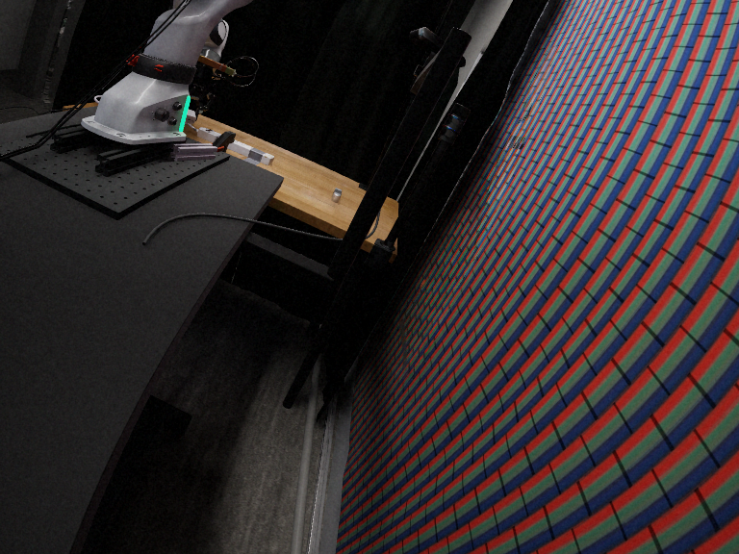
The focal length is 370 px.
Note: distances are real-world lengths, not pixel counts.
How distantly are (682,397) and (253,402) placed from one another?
129.8 cm

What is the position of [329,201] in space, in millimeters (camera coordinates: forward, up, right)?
(1092, 229, -121)

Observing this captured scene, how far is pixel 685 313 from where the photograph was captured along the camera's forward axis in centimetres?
23.0

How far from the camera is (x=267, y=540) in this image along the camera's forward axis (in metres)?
0.834

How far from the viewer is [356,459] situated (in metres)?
0.856

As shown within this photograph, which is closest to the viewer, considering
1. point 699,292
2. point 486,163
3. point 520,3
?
point 699,292

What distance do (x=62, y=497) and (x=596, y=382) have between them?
0.442m

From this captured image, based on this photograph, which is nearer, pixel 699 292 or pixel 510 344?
pixel 699 292

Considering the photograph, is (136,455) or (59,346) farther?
(136,455)

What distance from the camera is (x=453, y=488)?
0.432 m

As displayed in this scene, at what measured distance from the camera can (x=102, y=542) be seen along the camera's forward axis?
495 mm

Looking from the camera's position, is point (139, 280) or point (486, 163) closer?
point (139, 280)

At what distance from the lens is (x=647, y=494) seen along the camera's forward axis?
0.623ft

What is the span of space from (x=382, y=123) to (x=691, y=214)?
131.6 centimetres

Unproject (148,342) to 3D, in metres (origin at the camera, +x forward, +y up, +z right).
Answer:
(0.283, -0.059, -0.196)

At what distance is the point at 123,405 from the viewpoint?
22.2 centimetres

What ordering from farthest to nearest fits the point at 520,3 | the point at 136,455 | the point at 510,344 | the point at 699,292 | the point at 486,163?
the point at 520,3
the point at 486,163
the point at 136,455
the point at 510,344
the point at 699,292

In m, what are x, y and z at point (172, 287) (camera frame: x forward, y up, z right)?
(0.359, -0.011, -0.213)

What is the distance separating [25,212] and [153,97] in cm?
30.2

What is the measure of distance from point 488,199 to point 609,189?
0.427 metres

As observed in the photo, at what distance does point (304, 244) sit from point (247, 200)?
1025 mm

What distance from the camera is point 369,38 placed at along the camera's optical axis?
127.5 cm

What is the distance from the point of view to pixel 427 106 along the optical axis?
0.474 m
